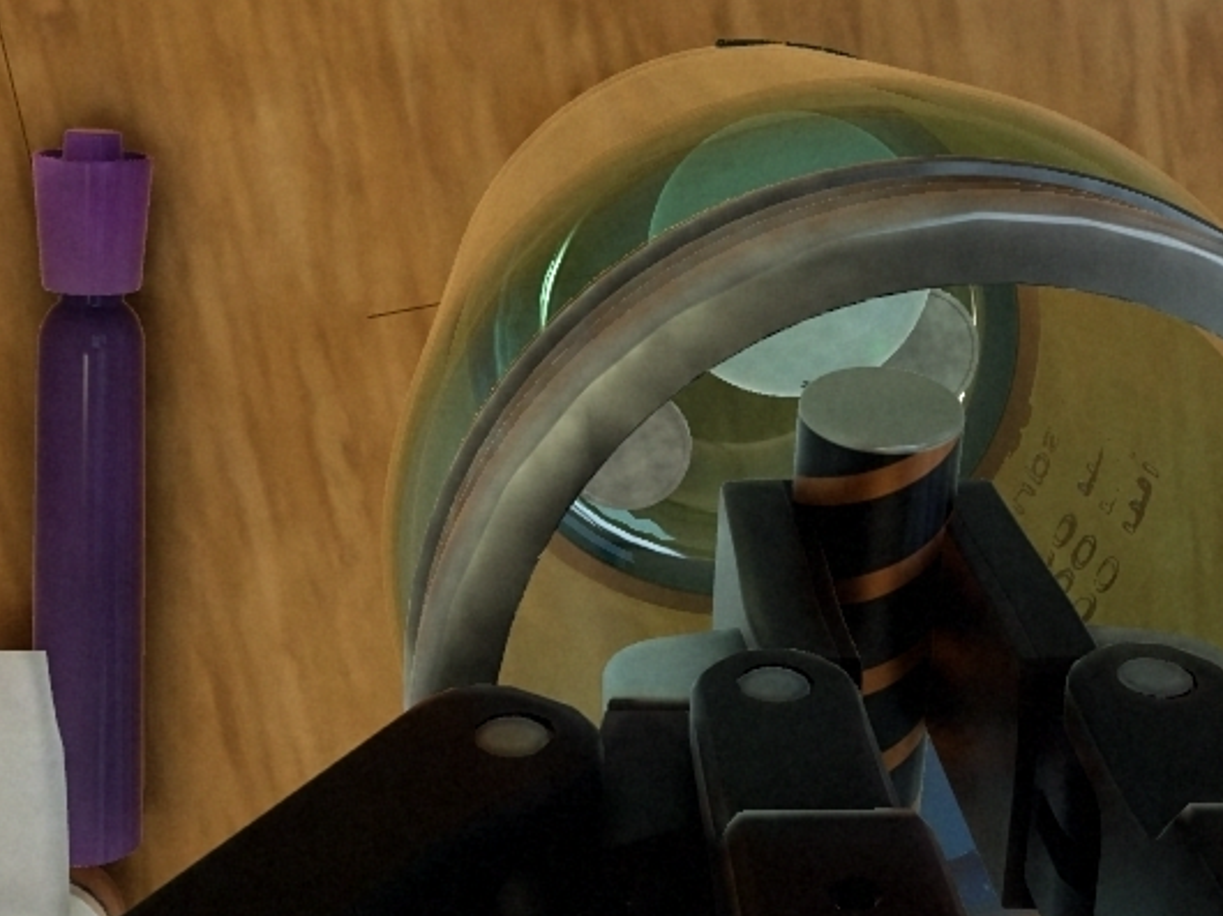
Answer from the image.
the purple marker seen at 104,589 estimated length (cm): 9.5
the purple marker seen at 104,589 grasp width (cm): 1.8
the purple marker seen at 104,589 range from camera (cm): 28.9
